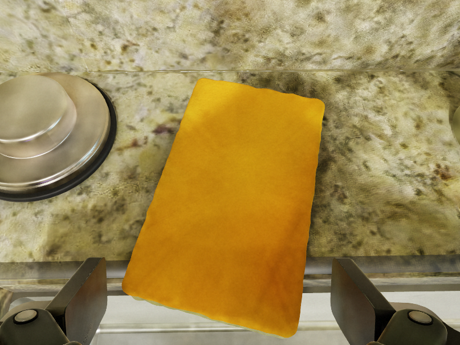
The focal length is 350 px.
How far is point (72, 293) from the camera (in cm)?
10.5
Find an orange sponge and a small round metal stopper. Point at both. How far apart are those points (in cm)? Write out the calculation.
Orange sponge: pixel (215, 219), depth ≈ 15.0 cm
Small round metal stopper: pixel (11, 153), depth ≈ 16.8 cm
Difference across the image ≈ 10.2 cm
Depth difference = 16.8 − 15.0 = 1.8 cm
Total distance = √(difference across the image² + depth difference²) = √(10.2² + 1.8²) = 10.4 cm
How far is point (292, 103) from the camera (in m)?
0.182
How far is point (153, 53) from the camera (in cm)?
20.6
